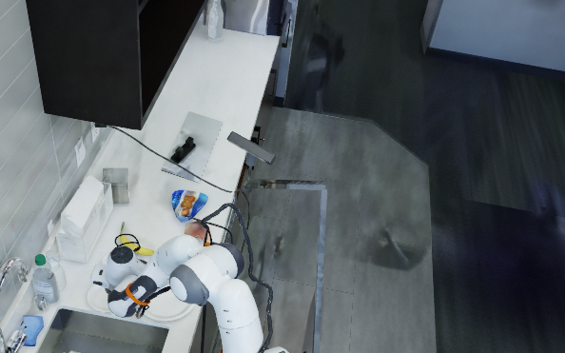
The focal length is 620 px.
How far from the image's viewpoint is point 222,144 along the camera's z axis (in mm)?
3009

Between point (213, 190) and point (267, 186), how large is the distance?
68.2 cm

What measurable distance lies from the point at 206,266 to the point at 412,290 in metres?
2.224

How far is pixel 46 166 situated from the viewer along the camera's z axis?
7.122 ft

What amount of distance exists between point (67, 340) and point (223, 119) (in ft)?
4.357

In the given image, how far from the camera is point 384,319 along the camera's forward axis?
3421 millimetres

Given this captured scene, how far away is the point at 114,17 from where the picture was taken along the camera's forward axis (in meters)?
1.800

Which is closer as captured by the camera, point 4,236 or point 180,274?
point 180,274

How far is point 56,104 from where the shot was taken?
6.697 feet

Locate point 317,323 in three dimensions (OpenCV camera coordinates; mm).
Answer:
(119, 504, 2123)

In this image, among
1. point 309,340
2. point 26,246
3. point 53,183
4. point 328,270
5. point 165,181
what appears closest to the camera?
point 26,246

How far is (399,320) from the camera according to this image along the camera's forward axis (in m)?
3.428

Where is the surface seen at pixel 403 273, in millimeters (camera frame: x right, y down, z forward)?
(719, 575, 3683)

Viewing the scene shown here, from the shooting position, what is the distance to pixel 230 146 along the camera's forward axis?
300.6 centimetres

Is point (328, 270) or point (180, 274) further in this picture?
point (328, 270)

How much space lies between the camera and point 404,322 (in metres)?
3.423

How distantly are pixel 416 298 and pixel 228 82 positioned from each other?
1617mm
